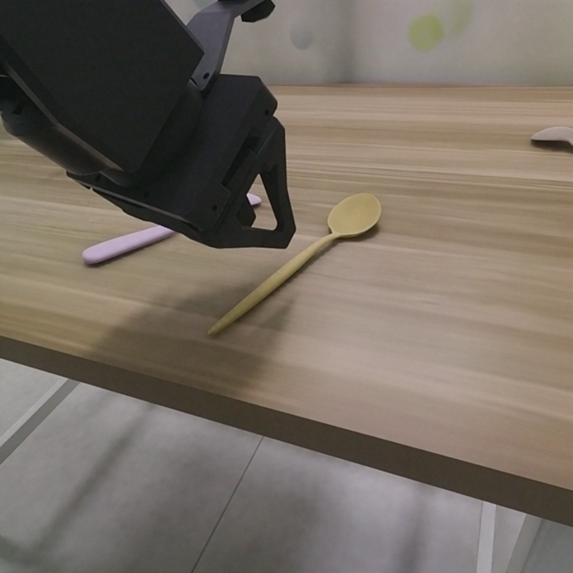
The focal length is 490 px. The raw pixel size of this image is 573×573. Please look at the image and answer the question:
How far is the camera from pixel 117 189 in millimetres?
216

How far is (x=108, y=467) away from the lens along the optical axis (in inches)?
43.07

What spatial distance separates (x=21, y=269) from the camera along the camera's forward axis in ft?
1.231

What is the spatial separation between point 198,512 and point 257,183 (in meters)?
0.778

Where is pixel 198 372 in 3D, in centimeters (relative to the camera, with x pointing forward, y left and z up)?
(26.6, 4.8, -4.7)

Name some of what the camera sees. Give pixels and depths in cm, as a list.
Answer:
- pink spoon (130, 239): 38.0 cm
- light grey spoon (558, 133): 45.8 cm
- yellow spoon (355, 211): 38.2 cm

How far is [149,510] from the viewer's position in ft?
3.281

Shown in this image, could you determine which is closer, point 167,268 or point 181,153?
point 181,153

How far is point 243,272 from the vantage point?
0.343 meters

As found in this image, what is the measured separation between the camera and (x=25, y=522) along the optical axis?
1003mm

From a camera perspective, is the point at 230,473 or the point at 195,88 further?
the point at 230,473

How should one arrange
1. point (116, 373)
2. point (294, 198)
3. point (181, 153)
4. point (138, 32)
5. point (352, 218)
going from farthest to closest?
1. point (294, 198)
2. point (352, 218)
3. point (116, 373)
4. point (181, 153)
5. point (138, 32)

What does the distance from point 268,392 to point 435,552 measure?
32.05 inches

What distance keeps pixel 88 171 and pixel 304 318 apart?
0.500 feet

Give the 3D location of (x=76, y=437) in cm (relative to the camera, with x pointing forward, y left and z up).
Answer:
(117.1, 50.7, -36.5)

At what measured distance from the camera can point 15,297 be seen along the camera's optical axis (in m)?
0.344

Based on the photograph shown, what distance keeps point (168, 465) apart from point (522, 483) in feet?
3.297

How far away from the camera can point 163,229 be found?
0.391 m
